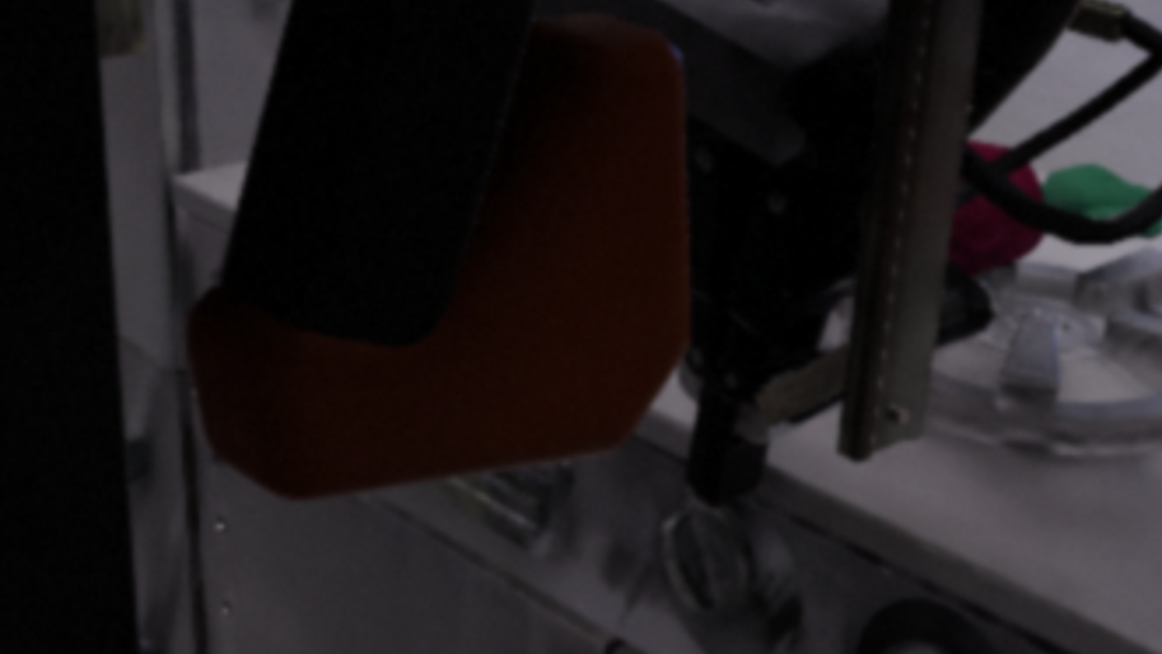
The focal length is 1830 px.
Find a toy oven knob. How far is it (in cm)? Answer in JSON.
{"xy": [712, 547], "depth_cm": 54.5}
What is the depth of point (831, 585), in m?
0.529
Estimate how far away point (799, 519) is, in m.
0.535
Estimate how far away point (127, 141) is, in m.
0.702
